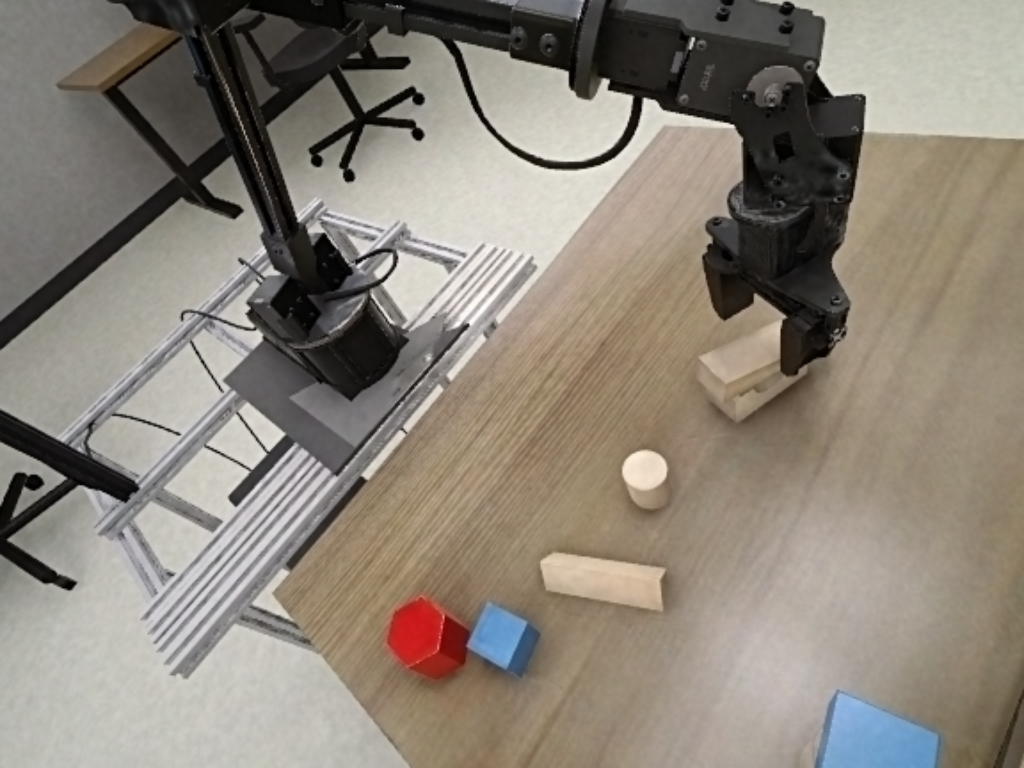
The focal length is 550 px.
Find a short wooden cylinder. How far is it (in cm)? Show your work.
Location: (644, 466)
Endpoints: (637, 451), (659, 506)
Size in the image = sqrt((659 - 637)**2 + (506 - 451)**2) = 59 px
True size ~ 4.0 cm
Depth = focal length * true size / size in the image = 550 * 4.0 / 59 = 37.3 cm
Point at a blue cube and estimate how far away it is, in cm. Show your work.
Location: (509, 651)
Endpoints: (476, 625), (531, 654)
Size in the image = sqrt((531 - 476)**2 + (654 - 625)**2) = 62 px
True size ~ 3.9 cm
Depth = focal length * true size / size in the image = 550 * 3.9 / 62 = 34.6 cm
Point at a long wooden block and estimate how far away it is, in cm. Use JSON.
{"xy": [736, 376], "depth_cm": 35.4}
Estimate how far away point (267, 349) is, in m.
0.652
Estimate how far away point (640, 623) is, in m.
0.333
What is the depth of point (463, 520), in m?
0.421
